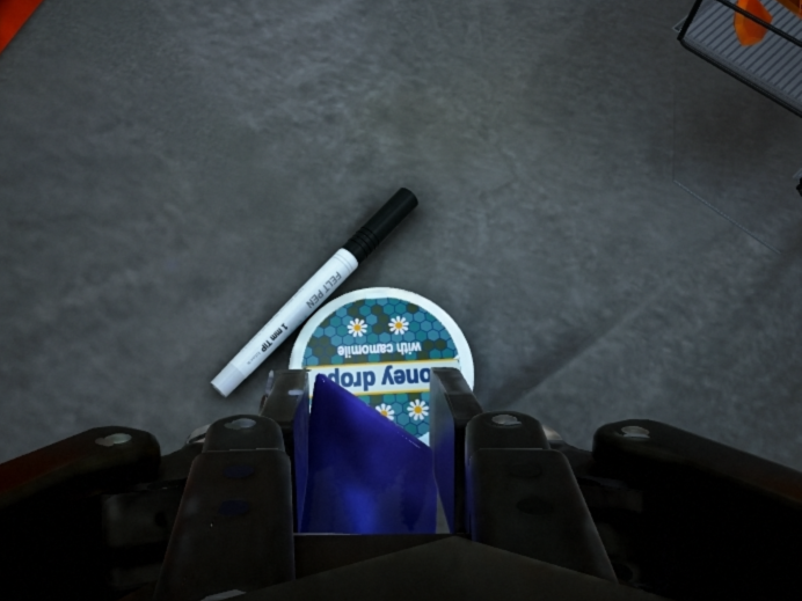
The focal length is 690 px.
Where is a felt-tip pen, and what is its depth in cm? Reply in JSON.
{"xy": [318, 281], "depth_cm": 32.1}
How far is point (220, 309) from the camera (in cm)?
32.8
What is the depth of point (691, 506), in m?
0.10
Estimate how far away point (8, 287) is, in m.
0.34
